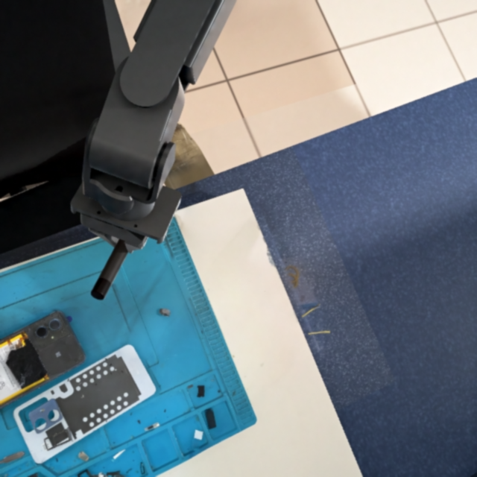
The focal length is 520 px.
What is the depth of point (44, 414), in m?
0.629
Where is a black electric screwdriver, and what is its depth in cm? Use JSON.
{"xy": [102, 281], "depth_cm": 57.9}
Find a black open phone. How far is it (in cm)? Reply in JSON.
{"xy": [36, 359], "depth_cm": 63.6}
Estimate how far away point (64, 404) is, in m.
0.639
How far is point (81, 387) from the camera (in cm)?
64.7
